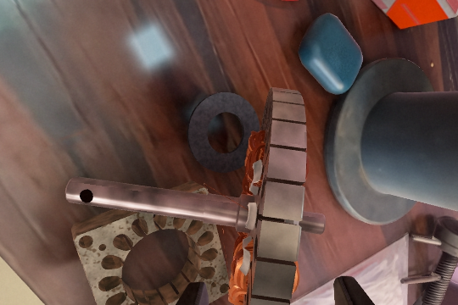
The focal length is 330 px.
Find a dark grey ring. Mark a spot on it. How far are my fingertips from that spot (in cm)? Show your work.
Where the fingertips would meet: at (270, 291), depth ≈ 9.8 cm
Dark grey ring: at (203, 157), depth ≈ 20.4 cm
Ahead = object depth - fingertip depth = 20.4 - 9.8 = 10.6 cm
Right of the fingertips ≈ -3.2 cm
Down from the fingertips ≈ -3.9 cm
Total distance = sqrt(ahead^2 + right^2 + down^2) = sqrt(10.6^2 + (-3.2)^2 + (-3.9)^2) = 11.7 cm
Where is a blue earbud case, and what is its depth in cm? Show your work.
Position in the image: (334, 51)
Opposite edges: (308, 28), (354, 79)
Size in pixels = sqrt((354 - 308)^2 + (79 - 28)^2) = 69 px
Actual size ≈ 5.0 cm
Depth = focal length * actual size / size in pixels = 330 * 5.0 / 69 = 23.9 cm
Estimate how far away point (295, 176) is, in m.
0.106
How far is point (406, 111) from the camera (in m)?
0.242
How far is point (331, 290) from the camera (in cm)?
27.5
